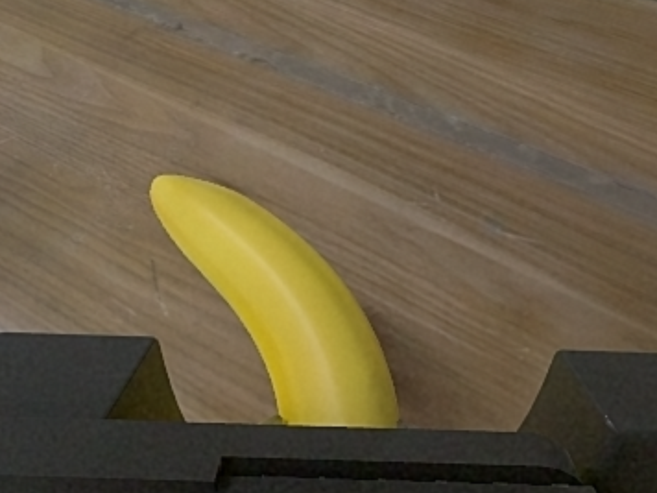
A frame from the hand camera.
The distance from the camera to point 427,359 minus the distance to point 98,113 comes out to -2.9 inches.
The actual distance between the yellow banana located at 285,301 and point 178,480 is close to 4.7 inches.
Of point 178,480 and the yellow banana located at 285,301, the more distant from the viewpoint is the yellow banana located at 285,301.
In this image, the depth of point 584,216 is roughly 12.3 inches.
